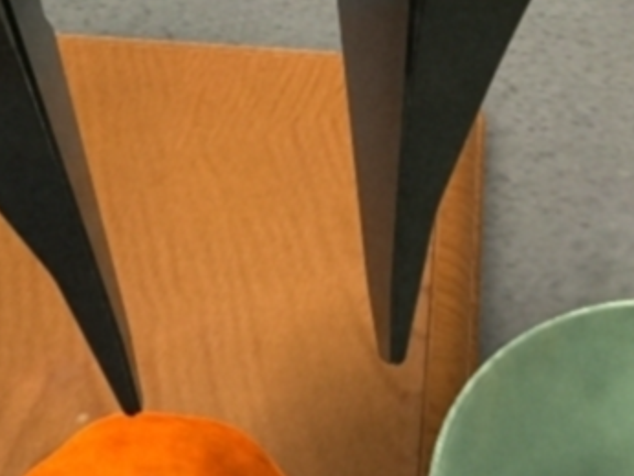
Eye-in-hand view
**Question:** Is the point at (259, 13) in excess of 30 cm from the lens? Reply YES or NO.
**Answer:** YES

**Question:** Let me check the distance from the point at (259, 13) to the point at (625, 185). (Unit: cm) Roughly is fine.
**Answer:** Somewhere around 18 cm.

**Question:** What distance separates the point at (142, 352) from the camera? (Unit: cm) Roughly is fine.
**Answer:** 36 cm from the camera.

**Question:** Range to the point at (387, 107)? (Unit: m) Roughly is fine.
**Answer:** Its depth is about 0.18 m.

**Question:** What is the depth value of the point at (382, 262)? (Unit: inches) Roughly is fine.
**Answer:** I'd say 8 in.

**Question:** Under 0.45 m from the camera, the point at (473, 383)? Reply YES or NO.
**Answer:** YES

